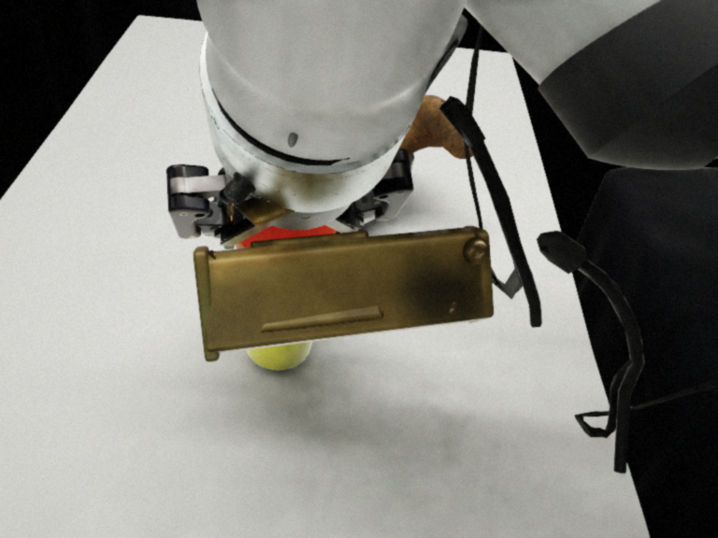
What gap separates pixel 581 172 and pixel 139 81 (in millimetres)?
972

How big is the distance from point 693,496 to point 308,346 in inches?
13.08

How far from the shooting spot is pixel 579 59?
0.196 meters

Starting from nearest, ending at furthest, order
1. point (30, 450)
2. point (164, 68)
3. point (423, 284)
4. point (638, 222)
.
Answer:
point (423, 284) → point (30, 450) → point (638, 222) → point (164, 68)

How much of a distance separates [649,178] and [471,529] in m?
0.442

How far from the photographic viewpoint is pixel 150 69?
878 millimetres

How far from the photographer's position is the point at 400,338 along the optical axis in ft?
1.824

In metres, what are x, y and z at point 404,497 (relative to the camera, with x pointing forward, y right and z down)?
(0.448, 0.033, 0.165)

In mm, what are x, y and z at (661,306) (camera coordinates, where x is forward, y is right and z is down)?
(570, 277, 35)

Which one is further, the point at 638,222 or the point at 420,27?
the point at 638,222

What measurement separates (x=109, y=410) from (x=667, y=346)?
475mm

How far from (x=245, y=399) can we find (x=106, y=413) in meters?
0.106

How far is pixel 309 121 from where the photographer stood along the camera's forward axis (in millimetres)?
212

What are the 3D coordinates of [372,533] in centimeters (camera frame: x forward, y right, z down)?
(42.7, 0.9, 18.2)

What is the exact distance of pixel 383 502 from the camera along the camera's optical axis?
0.444m

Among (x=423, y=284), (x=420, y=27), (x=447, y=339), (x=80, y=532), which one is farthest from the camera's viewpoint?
(x=447, y=339)

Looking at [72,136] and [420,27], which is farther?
[72,136]

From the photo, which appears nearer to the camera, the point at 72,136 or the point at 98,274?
the point at 98,274

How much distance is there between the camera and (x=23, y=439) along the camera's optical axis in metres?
0.458

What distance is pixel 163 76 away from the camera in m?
0.867

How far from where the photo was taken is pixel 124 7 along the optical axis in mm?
1222

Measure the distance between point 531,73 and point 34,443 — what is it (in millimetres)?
428

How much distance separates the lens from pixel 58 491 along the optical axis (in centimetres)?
43.2
